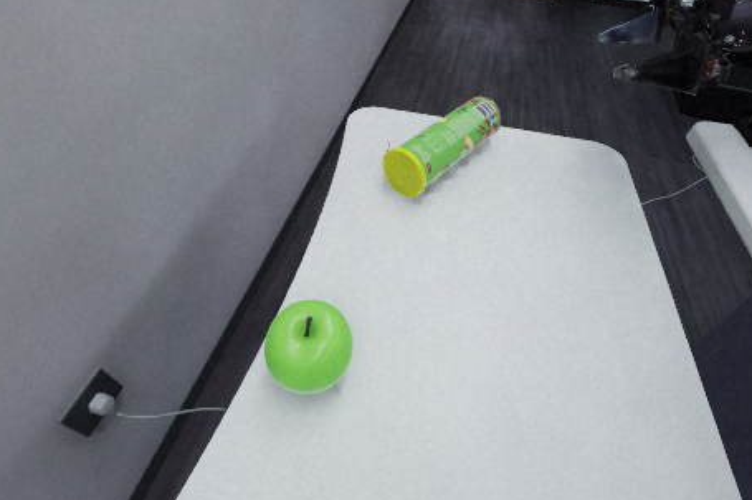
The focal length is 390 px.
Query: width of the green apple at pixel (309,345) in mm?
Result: 76
